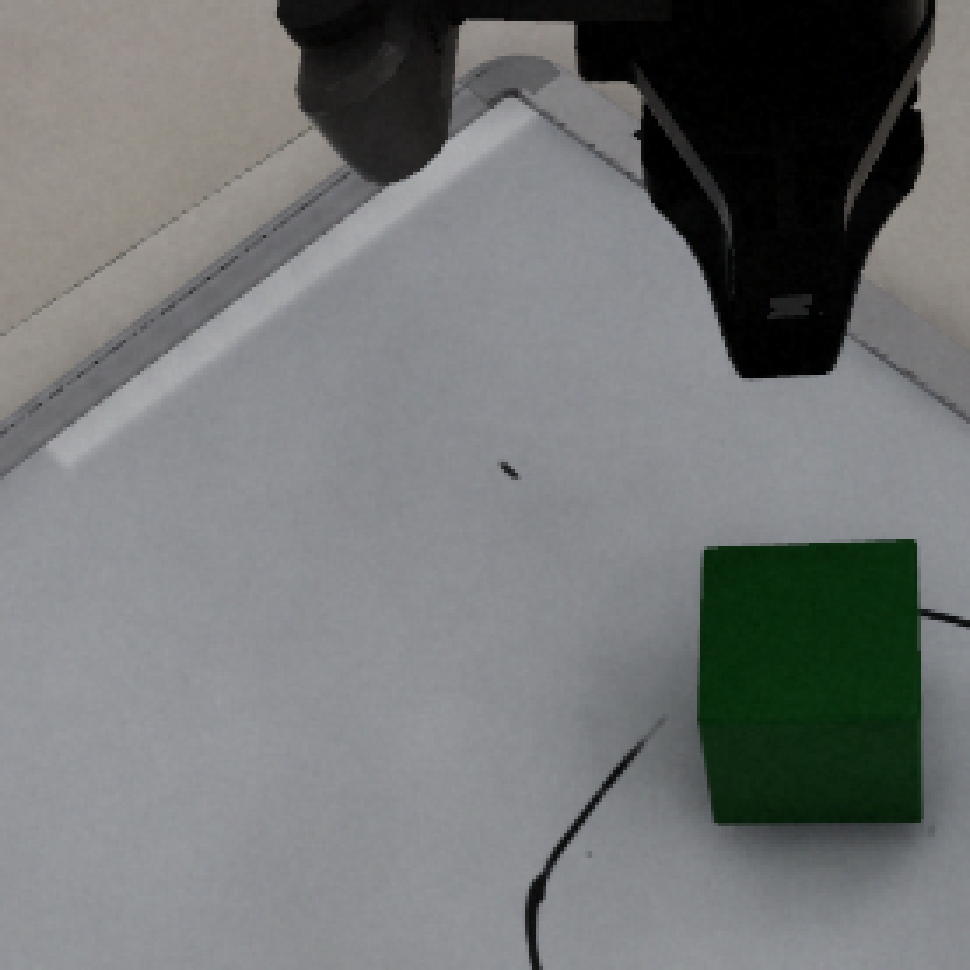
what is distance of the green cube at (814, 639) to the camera 564mm
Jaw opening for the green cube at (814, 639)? 48mm
